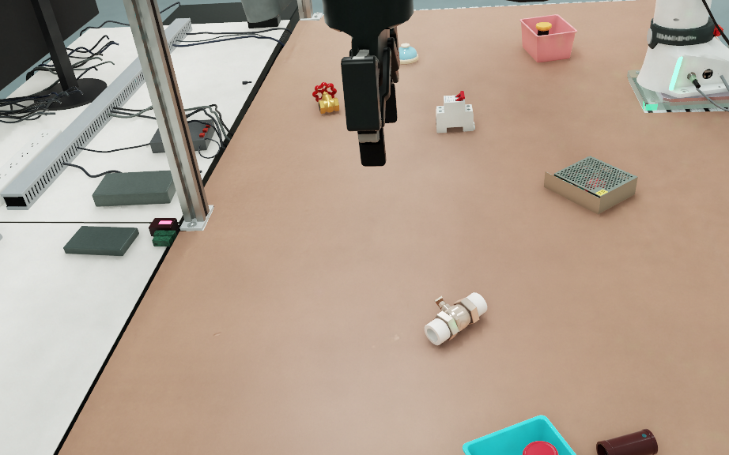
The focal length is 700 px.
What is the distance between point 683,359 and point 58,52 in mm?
1686

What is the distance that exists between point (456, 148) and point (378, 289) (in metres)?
0.492

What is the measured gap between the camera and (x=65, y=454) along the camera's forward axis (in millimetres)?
902

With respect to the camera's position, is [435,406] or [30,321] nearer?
[435,406]

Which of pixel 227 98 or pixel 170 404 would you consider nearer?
pixel 170 404

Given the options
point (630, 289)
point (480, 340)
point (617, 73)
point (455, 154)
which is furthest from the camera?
point (617, 73)

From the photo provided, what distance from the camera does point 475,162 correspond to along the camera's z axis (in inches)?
57.06

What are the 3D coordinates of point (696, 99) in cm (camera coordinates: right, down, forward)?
(73.1, -28.2, 155.8)

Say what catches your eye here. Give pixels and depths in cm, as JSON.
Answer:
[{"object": "pink box", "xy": [560, 40], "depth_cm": 181.8}, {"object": "pipe fitting", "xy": [455, 323], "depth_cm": 100.8}, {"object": "grey box", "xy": [120, 189], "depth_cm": 143.4}, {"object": "white circuit breaker", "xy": [454, 118], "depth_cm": 154.6}, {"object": "grey metal power supply", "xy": [599, 186], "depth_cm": 126.6}, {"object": "dark brown cylinder", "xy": [637, 439], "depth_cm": 81.9}]

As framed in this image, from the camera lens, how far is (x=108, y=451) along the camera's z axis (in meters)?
0.901

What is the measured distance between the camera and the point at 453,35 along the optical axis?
206.9 centimetres

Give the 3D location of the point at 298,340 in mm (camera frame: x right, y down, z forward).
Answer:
(-100, 172, 1048)

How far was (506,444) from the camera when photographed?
800mm

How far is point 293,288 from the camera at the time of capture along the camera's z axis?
1153 mm

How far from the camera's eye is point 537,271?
1141mm

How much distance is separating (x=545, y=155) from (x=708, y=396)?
0.665 meters

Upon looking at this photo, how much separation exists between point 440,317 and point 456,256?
205mm

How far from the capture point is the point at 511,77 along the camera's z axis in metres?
1.790
